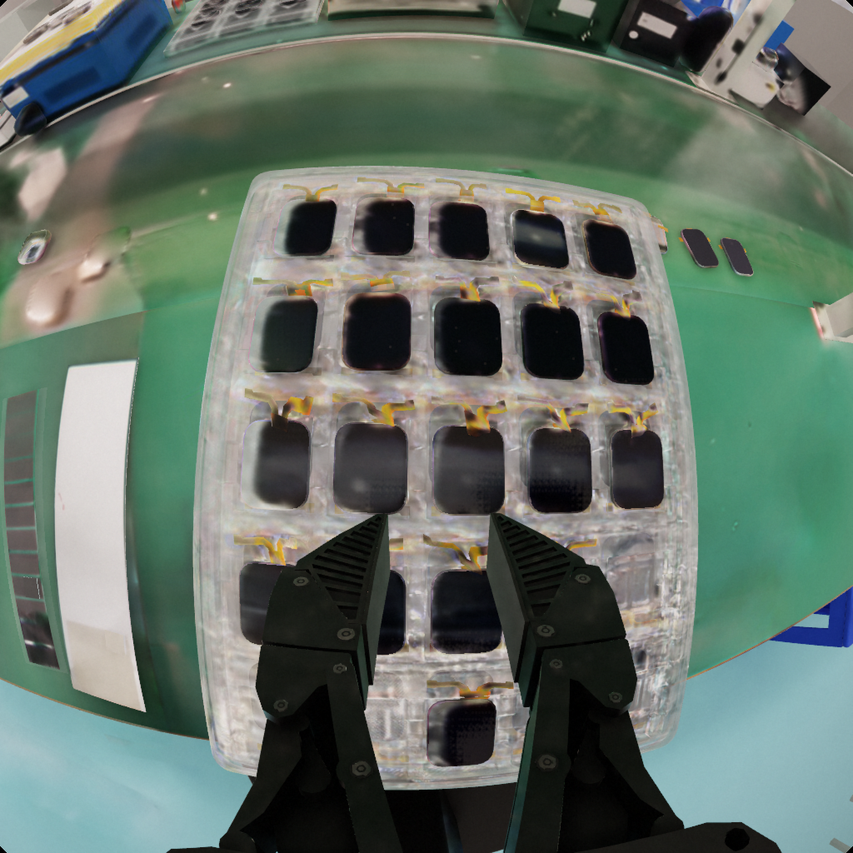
Please report the left/right offset of the white sheet at pixel 97,543 from the gripper. Reply in plain English.
Best guess: 25.1 cm to the left.
up/down in my cam frame to face the white sheet at pixel 97,543
Reply in plain English.
The answer is down.
Which is nearer the fingertip pads, point 11,551 or point 470,286? Reply in plain English.
Pretty sure it's point 470,286.
